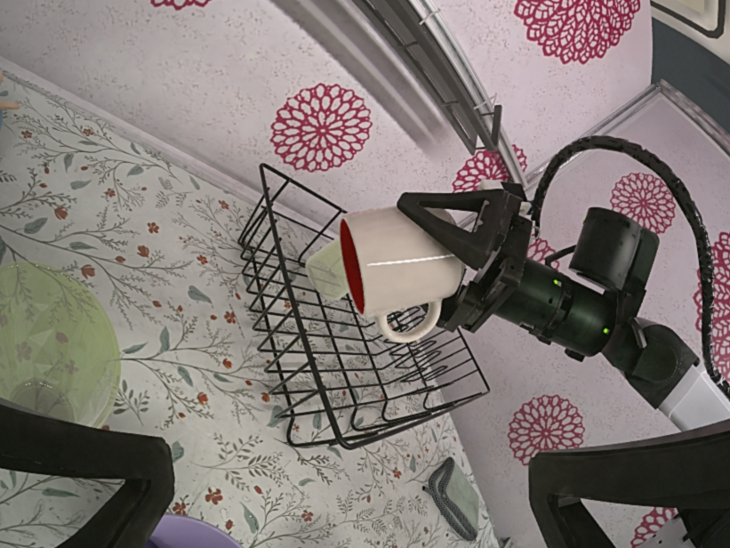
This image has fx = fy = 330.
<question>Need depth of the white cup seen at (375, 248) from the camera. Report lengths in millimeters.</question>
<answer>The camera is 221mm from the white cup seen at (375, 248).</answer>
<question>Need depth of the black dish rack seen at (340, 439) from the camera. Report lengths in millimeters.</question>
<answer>The camera is 218mm from the black dish rack seen at (340, 439).</answer>
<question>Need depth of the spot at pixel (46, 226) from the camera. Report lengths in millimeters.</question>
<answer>The camera is 207mm from the spot at pixel (46, 226).</answer>
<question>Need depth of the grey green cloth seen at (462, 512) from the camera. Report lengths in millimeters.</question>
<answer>The camera is 422mm from the grey green cloth seen at (462, 512).</answer>
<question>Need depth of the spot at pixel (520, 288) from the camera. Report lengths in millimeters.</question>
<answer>The camera is 230mm from the spot at pixel (520, 288).</answer>
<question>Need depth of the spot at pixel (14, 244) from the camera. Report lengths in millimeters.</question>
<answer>The camera is 170mm from the spot at pixel (14, 244).</answer>
